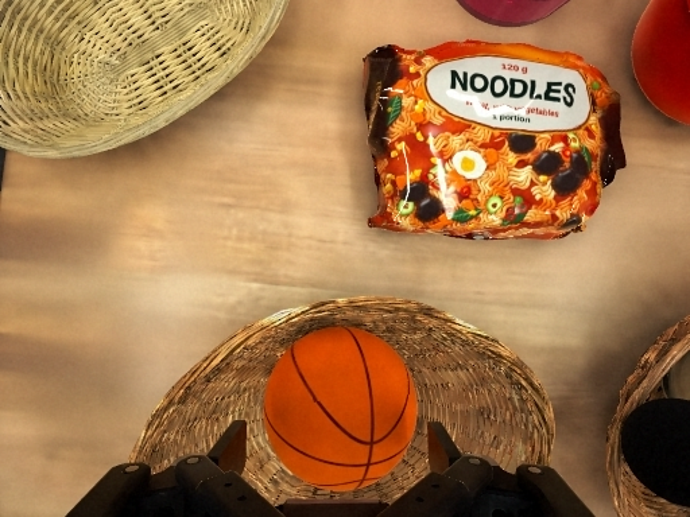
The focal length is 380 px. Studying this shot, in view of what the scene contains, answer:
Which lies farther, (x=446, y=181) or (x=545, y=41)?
(x=545, y=41)

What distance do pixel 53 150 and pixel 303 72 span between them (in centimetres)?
17.1

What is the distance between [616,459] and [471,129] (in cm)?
20.5

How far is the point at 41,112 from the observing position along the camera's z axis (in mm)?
258

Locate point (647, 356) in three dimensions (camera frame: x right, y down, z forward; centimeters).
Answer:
(19.0, 6.1, 23.9)

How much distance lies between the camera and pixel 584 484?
26.9 cm

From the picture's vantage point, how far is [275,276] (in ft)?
0.904

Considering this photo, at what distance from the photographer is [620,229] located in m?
0.277

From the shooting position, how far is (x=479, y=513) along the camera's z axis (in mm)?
128

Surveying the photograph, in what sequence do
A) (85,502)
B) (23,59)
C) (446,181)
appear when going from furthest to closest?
(23,59) → (446,181) → (85,502)

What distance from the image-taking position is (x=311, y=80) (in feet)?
0.926

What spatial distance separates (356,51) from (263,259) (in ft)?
0.555

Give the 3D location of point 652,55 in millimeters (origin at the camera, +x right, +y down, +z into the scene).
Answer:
(201, -133, 248)

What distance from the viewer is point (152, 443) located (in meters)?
0.199

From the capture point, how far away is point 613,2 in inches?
11.21

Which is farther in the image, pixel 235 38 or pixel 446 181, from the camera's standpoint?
pixel 235 38

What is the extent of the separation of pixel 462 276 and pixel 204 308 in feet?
0.619

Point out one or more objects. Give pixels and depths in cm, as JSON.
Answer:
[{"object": "pale yellow basket", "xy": [112, 73], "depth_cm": 27.7}, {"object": "orange ball", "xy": [338, 426], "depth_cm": 18.1}, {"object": "orange packet", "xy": [485, 138], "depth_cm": 23.0}]
